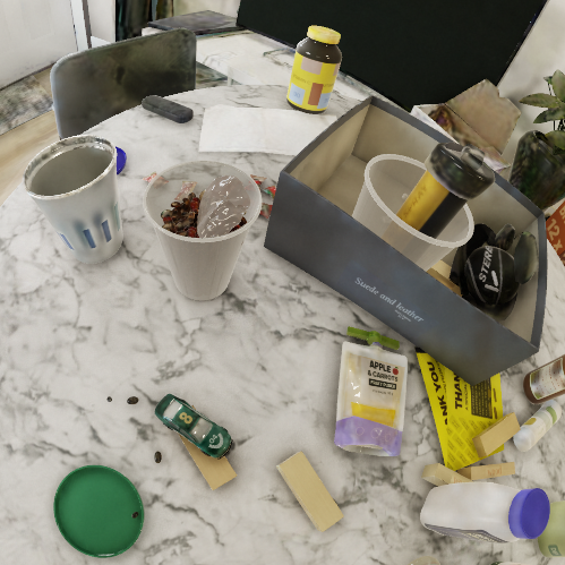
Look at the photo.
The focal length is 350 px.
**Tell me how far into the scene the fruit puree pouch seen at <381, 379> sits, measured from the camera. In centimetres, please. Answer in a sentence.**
The distance from the camera to the fruit puree pouch seen at <381, 379> is 32.8cm.

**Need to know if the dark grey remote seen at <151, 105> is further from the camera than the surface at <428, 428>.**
yes

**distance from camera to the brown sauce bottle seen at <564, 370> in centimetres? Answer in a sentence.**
The z-distance from the camera to the brown sauce bottle seen at <564, 370> is 32.7cm.

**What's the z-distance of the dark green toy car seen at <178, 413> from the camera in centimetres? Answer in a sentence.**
Looking through the camera, the dark green toy car seen at <178, 413> is about 26.5cm away.

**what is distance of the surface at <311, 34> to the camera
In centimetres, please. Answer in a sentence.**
The camera sees the surface at <311, 34> at a depth of 49.9cm.

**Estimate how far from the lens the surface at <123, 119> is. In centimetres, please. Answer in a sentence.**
The estimated depth of the surface at <123, 119> from the camera is 52.5cm.

